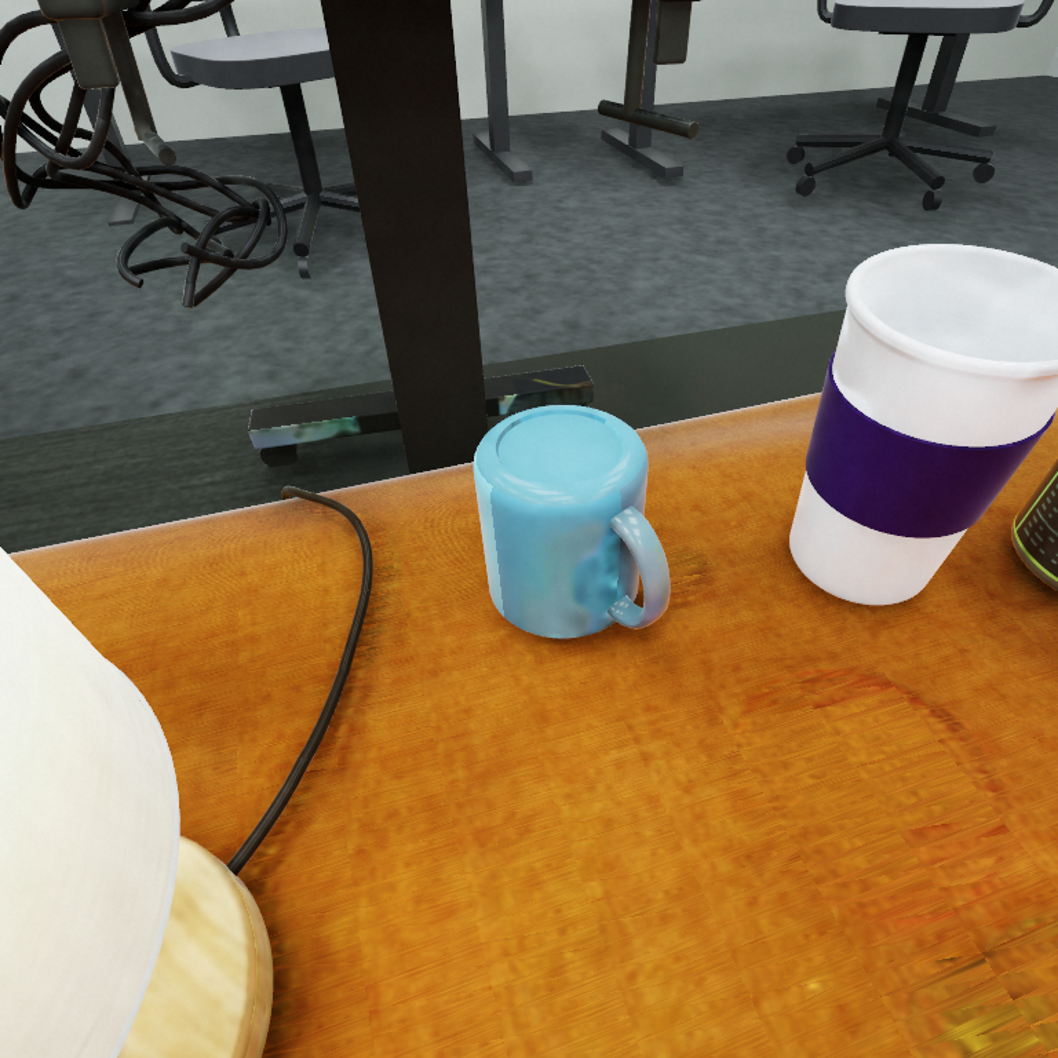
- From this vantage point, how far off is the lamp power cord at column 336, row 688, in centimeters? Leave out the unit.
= 31.6
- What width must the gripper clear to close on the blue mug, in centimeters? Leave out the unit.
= 7.4
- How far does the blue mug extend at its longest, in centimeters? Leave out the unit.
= 11.2
